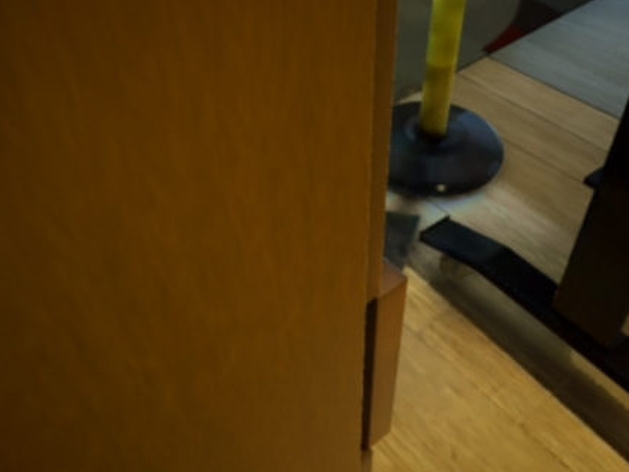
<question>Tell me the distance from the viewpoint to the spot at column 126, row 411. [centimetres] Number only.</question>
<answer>14.4</answer>
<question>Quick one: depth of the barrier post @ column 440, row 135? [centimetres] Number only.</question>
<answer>137.9</answer>
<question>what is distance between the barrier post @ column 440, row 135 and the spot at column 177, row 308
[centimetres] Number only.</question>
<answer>130.8</answer>
